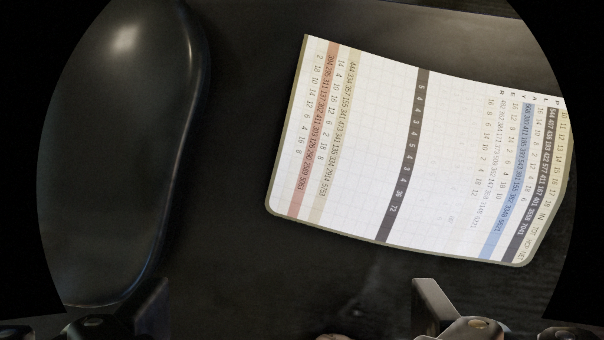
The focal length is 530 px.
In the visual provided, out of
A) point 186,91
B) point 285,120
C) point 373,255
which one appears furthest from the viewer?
point 373,255

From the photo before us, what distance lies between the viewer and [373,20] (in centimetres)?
28.1

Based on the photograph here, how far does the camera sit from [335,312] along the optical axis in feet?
0.988

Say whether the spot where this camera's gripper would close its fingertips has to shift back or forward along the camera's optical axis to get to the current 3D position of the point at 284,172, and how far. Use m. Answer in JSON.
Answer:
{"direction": "forward", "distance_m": 0.097}

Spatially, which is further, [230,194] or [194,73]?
[230,194]

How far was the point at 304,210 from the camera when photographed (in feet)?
0.940

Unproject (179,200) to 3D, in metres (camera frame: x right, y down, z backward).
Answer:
(-0.066, 0.016, -0.283)

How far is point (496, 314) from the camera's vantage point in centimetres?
30.2

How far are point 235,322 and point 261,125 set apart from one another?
0.372 feet

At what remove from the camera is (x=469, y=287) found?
0.985 feet

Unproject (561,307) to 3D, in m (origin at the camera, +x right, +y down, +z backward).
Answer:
(0.008, 0.004, -0.016)

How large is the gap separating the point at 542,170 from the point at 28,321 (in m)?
0.296

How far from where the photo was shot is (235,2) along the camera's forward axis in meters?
0.279

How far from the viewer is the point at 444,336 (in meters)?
0.121

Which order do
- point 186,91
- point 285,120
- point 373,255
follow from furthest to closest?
1. point 373,255
2. point 285,120
3. point 186,91

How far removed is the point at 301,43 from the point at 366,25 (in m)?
0.036

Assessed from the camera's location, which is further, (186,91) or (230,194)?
(230,194)

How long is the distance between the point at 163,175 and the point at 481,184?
6.41 inches

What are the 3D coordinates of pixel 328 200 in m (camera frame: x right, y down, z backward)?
(0.014, 0.016, -0.283)

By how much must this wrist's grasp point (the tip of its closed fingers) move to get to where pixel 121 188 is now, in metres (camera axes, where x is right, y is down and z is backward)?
(-0.080, -0.035, -0.060)

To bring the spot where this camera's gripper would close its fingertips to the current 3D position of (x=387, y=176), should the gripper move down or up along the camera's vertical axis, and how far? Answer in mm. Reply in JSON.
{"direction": "up", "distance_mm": 41}

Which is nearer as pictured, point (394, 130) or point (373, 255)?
point (394, 130)

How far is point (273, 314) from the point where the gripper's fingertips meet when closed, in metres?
0.124

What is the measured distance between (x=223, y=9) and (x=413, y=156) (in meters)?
0.127

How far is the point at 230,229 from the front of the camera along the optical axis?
0.295 m

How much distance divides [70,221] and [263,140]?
10.5cm

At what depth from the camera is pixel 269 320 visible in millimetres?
301
